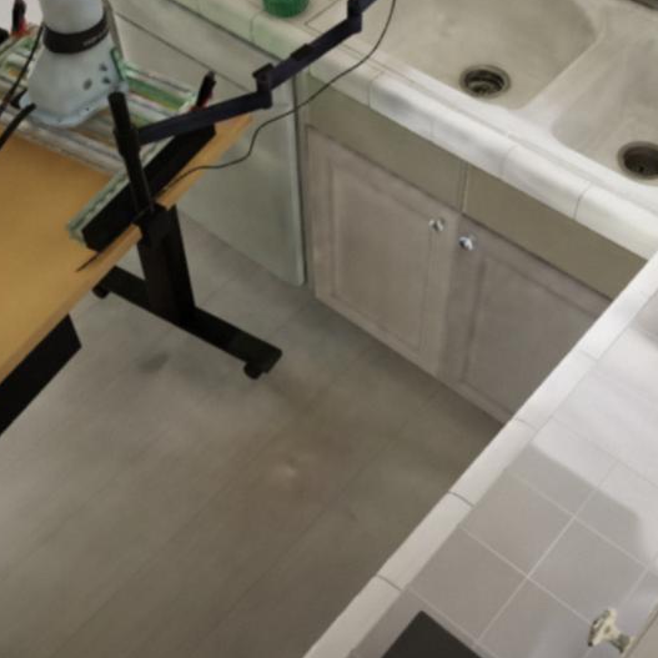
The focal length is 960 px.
Would you say the sink cabinet door seen at (375, 247) lies more than 100cm from where the camera is? (Y/N) Y.
Would you say the spot at pixel (287, 106) lies more than 88cm from where the camera is? (Y/N) Y.
Would you say the spot at pixel (21, 372) lies more than 100cm from where the camera is? (Y/N) Y.
Would you say the spot at pixel (182, 306) lies more than 500cm from where the camera is? (Y/N) N.
Would you say the spot at pixel (603, 237) lies more than 70cm from where the camera is? (Y/N) Y.
Would you say the spot at pixel (131, 279) lies more than 210cm from where the camera is? (Y/N) Y.
How far do you reckon the sink cabinet door seen at (375, 247) is from the spot at pixel (603, 237) (cm)? I get 65cm.
Give an estimate of the distance between the spot at pixel (187, 60) and the spot at pixel (182, 306). In cm, please. They're about 63cm apart.
